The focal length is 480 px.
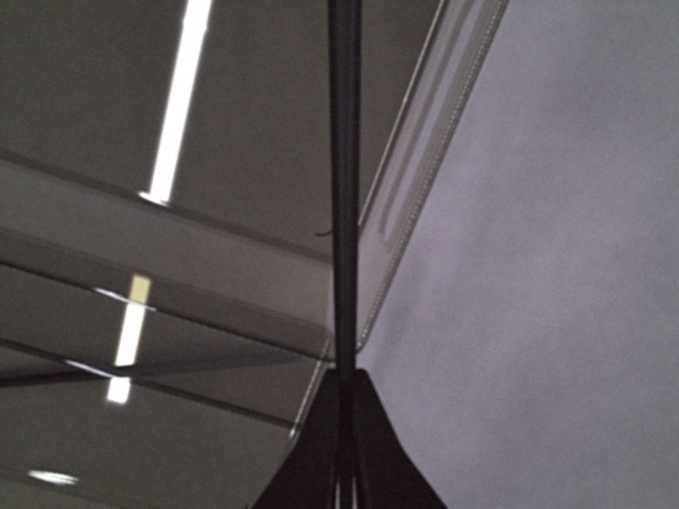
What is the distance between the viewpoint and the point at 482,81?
0.639 ft

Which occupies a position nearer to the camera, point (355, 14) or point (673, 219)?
point (355, 14)

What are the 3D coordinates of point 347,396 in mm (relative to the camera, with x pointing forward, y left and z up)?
(121, -2, -35)

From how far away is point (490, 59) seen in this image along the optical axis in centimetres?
19.2

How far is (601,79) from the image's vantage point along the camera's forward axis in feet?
0.635

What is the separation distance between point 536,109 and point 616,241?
0.072 metres

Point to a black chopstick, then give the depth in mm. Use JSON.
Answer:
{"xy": [342, 153], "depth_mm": 96}

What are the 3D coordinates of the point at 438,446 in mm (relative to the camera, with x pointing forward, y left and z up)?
(262, -53, -104)

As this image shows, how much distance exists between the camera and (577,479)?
10.57 inches

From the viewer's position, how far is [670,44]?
0.618 ft

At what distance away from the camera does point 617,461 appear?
26.3cm

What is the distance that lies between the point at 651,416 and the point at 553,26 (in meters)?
0.201

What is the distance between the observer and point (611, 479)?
26.8 cm

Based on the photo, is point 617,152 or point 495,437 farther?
point 495,437

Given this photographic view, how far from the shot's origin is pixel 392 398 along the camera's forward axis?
0.825ft

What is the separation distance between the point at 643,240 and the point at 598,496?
0.501 feet

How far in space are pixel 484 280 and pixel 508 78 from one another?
0.089 metres

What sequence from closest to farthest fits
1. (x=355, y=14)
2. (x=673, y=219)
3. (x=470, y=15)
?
(x=355, y=14)
(x=470, y=15)
(x=673, y=219)
